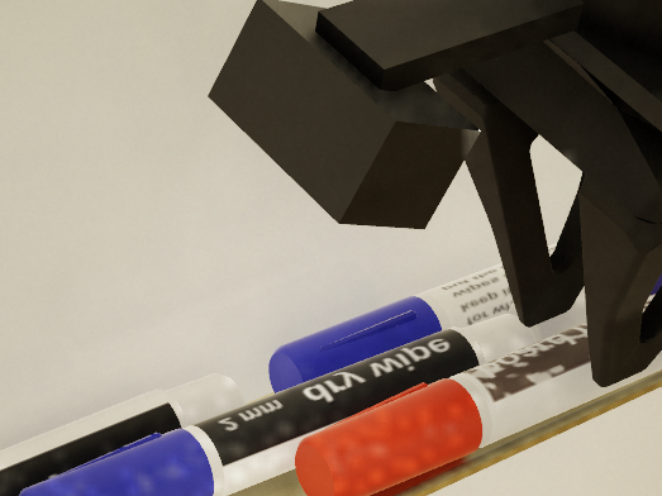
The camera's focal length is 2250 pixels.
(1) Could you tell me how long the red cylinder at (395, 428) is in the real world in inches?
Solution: 1.7 in
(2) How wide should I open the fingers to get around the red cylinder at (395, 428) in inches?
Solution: 0.7 in
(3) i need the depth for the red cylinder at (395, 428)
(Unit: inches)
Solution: 19.7 in
